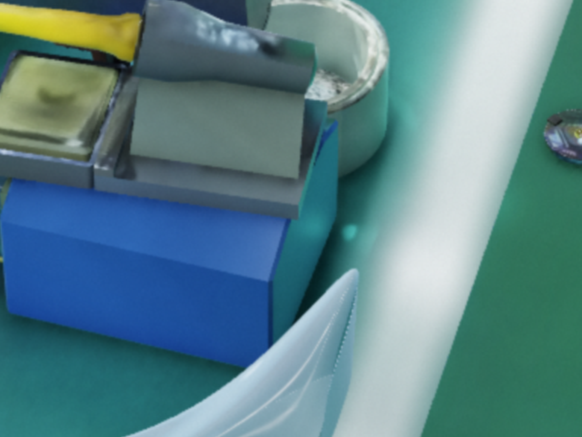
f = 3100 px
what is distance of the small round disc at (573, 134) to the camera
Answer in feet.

5.6 feet

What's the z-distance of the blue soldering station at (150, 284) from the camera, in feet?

5.1 feet

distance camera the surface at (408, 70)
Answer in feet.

5.7 feet

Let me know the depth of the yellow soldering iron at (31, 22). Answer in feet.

5.0 feet

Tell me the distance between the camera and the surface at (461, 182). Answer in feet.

5.5 feet

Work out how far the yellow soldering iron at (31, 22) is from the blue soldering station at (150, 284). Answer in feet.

0.5 feet

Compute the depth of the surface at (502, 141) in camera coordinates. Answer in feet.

5.6 feet

